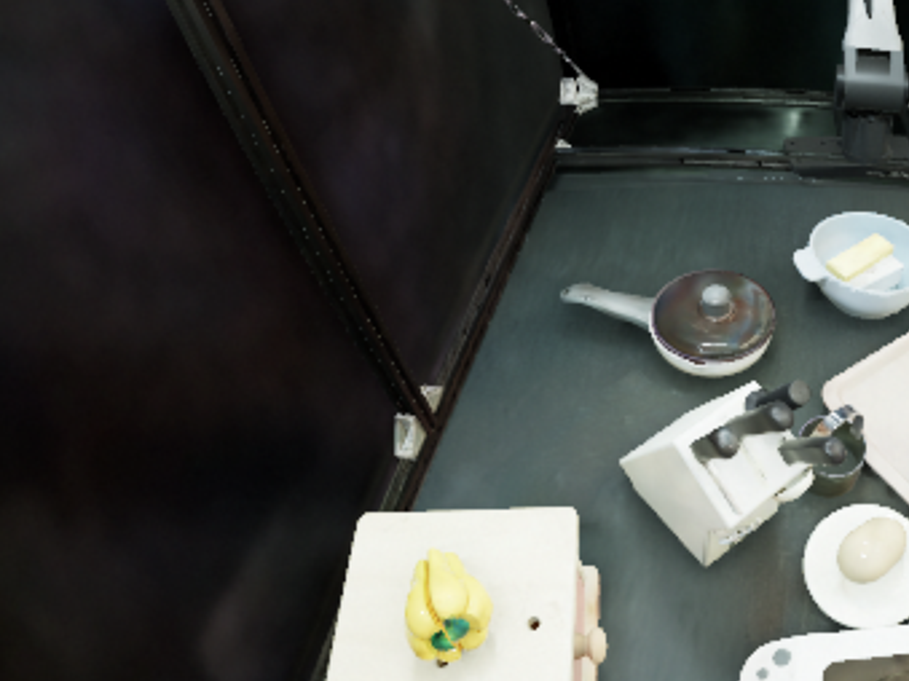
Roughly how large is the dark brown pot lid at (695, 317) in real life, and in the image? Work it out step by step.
Physical size ≈ 11.0 cm
Edge pixels: (651, 317), (774, 317)
Apparent size = 774 - 651 = 123 px
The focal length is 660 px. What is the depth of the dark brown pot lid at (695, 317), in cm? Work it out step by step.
Distance from the camera = focal length * physical size / apparent size = 660 * 11.0 / 123 = 59.0 cm
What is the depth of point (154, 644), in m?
0.323
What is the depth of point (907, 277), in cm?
56.7
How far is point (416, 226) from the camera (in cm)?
56.9
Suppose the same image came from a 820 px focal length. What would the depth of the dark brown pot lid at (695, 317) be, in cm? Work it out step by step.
Distance from the camera = focal length * physical size / apparent size = 820 * 11.0 / 123 = 73.3 cm
